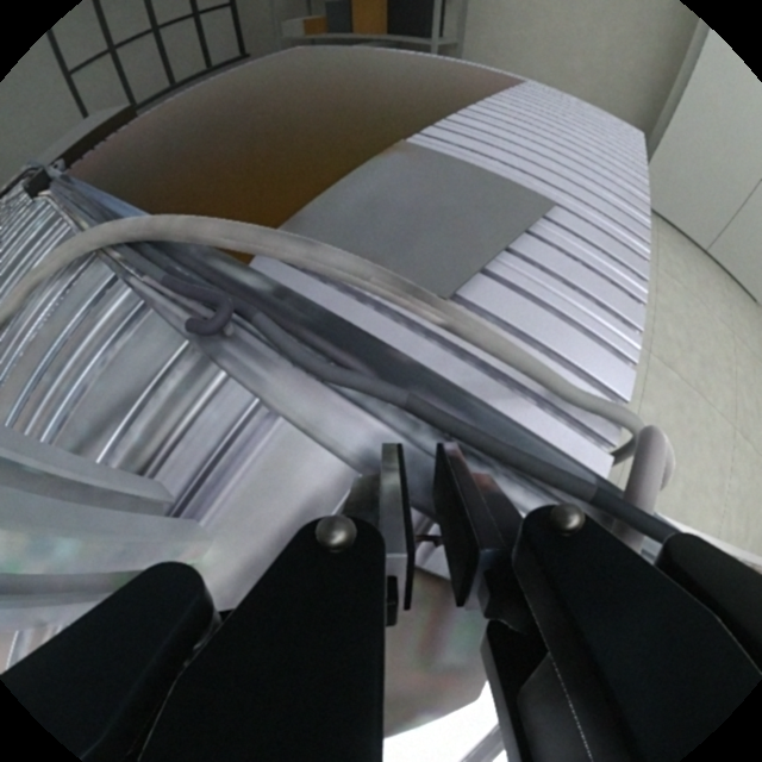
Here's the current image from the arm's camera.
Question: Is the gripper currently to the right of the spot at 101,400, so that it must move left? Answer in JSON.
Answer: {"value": true}

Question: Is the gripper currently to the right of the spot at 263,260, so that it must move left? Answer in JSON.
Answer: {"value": true}

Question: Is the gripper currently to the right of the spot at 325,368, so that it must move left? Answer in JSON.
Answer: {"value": true}

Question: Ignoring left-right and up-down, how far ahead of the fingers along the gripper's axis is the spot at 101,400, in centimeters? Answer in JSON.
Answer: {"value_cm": 2.2}

